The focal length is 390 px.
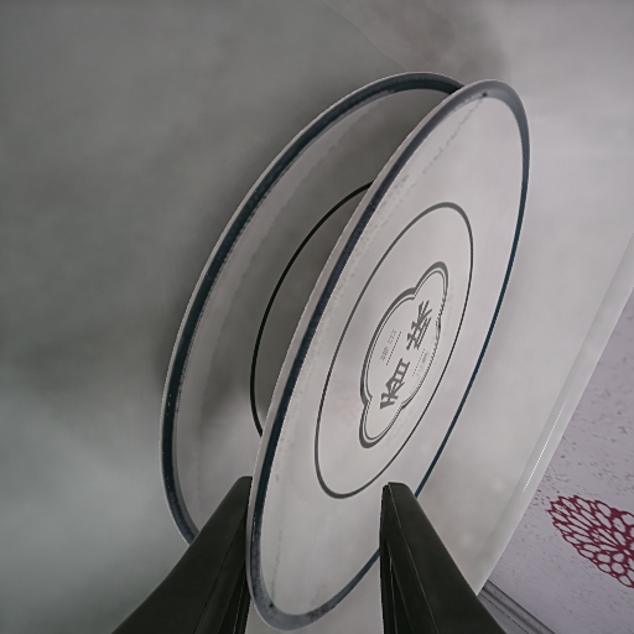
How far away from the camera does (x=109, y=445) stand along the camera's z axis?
0.098m

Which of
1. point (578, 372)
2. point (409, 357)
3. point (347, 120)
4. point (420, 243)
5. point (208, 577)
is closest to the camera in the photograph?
point (208, 577)

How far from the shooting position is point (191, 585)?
0.200ft

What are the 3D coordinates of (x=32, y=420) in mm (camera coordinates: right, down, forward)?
(-60, 22, 83)

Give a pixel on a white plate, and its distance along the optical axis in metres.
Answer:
(375,386), 0.138 metres

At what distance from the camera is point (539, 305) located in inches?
8.73

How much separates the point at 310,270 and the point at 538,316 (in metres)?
0.165

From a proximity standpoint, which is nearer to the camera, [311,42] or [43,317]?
[43,317]

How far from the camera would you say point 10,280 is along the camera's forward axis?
71 mm

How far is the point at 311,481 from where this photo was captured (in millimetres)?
119

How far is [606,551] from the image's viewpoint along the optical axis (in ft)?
1.627

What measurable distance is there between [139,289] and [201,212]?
23 millimetres

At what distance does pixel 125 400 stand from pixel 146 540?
0.053 metres

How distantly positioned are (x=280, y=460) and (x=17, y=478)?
0.057 m

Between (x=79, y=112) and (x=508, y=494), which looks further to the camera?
(x=508, y=494)

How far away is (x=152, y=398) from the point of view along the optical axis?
4.02 inches

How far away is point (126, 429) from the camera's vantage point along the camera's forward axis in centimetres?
10.0

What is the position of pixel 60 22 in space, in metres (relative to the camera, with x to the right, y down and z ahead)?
(-0.042, -0.048, 0.064)
